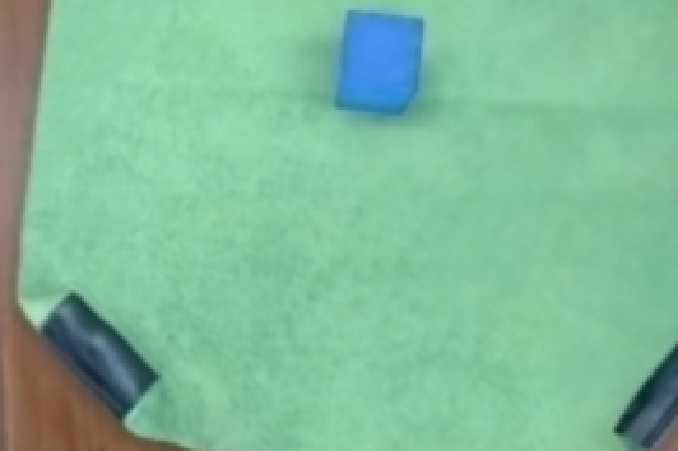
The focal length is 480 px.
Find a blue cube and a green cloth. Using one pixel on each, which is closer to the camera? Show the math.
Blue cube: pixel (383, 80), depth ~ 17.7 cm
Green cloth: pixel (258, 243), depth ~ 19.8 cm
Depths: 17.7 < 19.8
Closer to the camera: blue cube
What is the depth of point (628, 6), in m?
0.210
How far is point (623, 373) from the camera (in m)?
0.190
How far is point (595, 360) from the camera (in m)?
0.191
